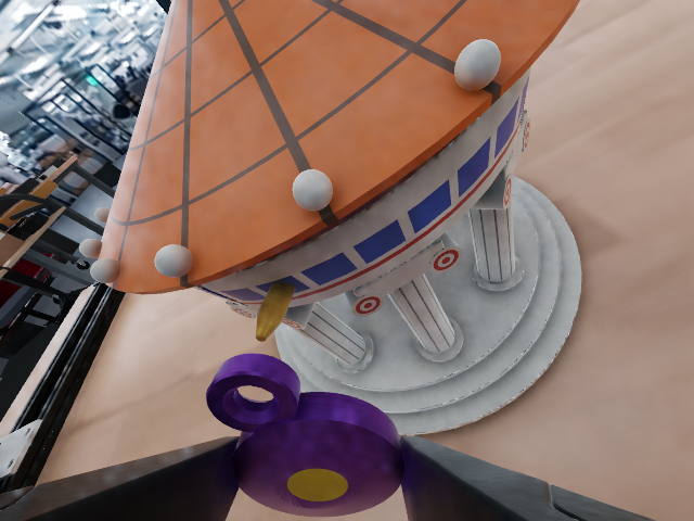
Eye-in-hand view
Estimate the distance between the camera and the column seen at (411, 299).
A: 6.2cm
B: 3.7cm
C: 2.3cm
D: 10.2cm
D
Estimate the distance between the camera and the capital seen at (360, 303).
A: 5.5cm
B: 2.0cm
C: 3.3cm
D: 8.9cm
D
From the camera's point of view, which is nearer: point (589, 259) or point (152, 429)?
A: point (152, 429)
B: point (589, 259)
B
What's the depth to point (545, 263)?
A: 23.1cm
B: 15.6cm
B
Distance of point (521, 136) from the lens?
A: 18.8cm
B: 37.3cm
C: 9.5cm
C
